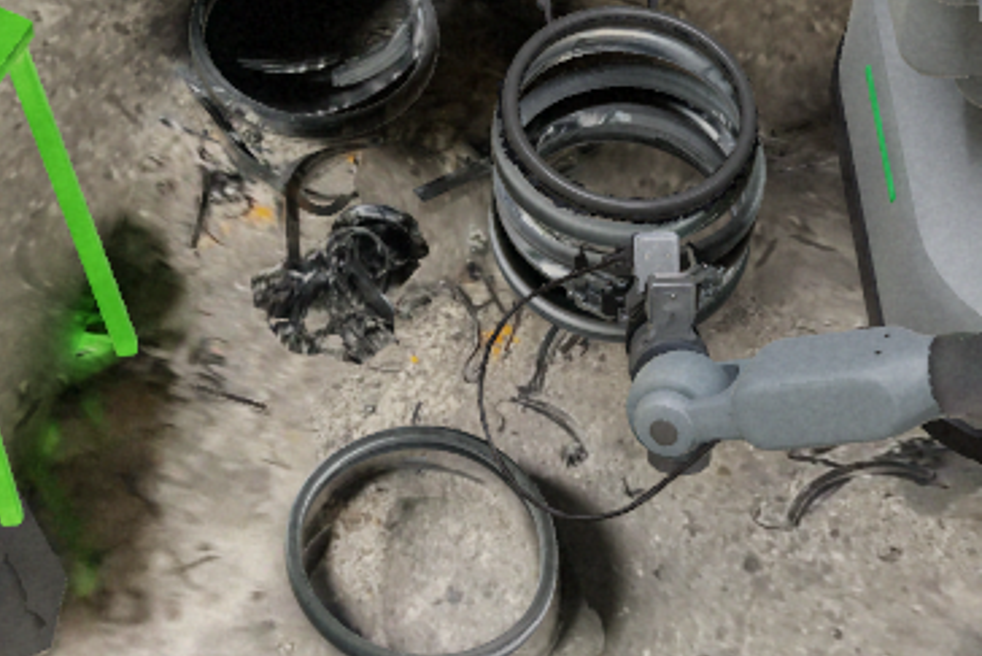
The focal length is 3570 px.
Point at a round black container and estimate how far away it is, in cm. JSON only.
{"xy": [338, 125], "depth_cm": 370.9}
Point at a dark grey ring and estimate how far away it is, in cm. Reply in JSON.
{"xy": [724, 174], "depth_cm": 345.7}
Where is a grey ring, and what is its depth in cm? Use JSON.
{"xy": [713, 155], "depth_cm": 364.3}
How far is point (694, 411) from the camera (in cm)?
314.7
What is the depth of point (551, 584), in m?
3.380
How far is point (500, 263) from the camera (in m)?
3.610
